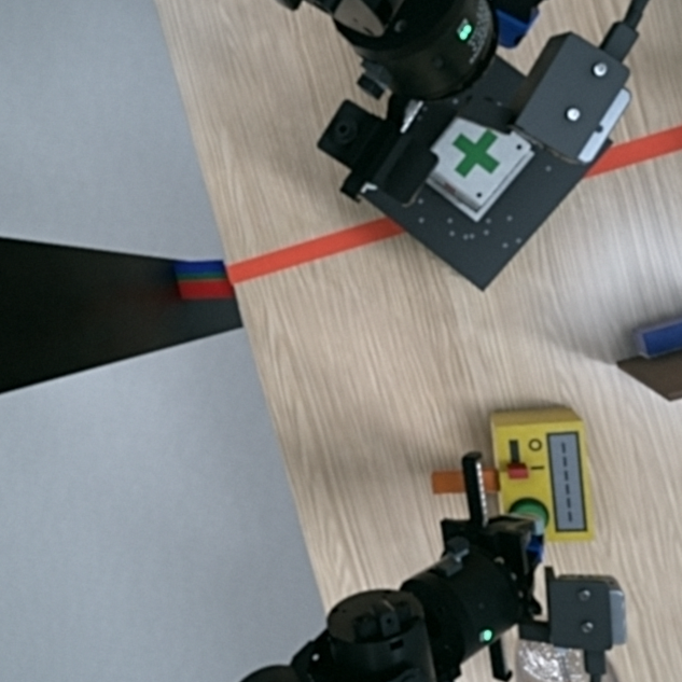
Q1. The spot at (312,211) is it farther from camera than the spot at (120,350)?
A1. yes

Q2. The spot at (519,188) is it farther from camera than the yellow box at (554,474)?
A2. no

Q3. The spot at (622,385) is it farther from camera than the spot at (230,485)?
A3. no

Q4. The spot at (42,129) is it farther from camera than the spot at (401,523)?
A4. yes

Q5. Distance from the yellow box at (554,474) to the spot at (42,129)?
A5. 1368 mm

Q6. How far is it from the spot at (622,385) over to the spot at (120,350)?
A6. 429 mm

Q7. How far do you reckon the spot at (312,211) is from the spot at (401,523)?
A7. 312 mm

